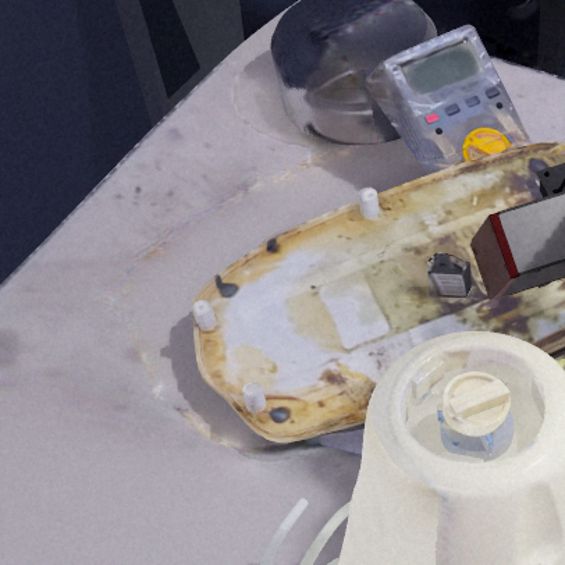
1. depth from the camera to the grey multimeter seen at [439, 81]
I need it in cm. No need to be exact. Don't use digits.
one hundred thirty-three centimetres
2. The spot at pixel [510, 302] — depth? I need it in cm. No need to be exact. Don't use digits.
one hundred twenty-one centimetres
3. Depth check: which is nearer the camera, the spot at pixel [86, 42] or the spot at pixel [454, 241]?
the spot at pixel [454, 241]
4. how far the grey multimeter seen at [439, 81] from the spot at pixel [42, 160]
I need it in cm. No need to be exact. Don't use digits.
one hundred thirty-six centimetres
